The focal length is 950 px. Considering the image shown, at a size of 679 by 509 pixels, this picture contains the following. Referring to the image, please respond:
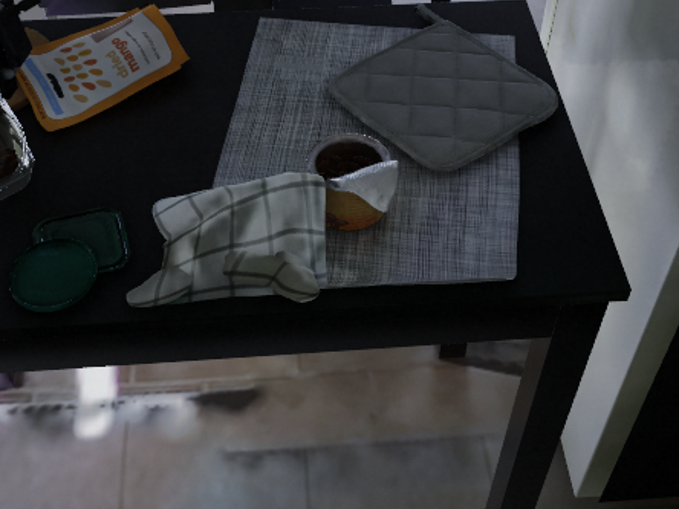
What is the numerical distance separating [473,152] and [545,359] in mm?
244

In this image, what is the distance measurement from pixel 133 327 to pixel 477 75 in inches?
20.24

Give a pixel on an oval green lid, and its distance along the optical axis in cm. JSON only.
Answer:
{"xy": [74, 269], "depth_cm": 94.7}

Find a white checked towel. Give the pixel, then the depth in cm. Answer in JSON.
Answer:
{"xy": [260, 254], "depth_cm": 90.8}

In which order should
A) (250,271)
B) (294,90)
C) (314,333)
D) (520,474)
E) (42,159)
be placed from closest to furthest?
(250,271) < (314,333) < (42,159) < (294,90) < (520,474)

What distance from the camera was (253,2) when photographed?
1.45 m

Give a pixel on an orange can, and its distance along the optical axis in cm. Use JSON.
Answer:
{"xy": [357, 208], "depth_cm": 96.7}

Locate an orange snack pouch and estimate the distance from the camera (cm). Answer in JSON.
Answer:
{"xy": [142, 49], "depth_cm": 113.1}

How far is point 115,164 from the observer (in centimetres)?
106.1

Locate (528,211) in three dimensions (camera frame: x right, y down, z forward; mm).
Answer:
(201, -46, 1016)

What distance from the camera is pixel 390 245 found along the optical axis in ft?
3.22

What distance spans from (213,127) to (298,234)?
0.818ft

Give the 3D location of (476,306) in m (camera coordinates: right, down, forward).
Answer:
(0.136, 0.051, 0.945)

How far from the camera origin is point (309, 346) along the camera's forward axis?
998 millimetres

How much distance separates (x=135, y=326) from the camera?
924mm

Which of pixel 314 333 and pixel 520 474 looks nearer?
pixel 314 333

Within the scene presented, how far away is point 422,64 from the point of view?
3.802 ft

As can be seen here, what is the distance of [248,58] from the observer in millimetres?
1183

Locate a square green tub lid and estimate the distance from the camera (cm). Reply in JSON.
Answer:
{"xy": [103, 239], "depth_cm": 98.0}

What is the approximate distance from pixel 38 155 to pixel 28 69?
0.13 metres

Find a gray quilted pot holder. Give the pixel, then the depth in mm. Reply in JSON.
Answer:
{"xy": [436, 115], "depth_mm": 1097}

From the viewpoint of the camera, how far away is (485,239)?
0.99 metres

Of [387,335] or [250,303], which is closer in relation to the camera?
[250,303]
